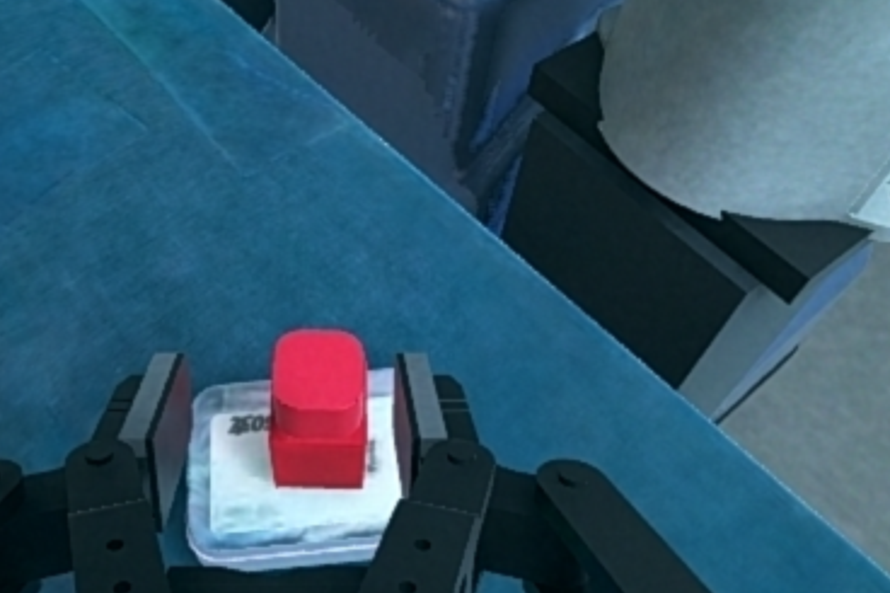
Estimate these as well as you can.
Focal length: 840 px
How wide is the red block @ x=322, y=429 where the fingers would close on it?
3 cm
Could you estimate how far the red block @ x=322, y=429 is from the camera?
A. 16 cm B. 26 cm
B
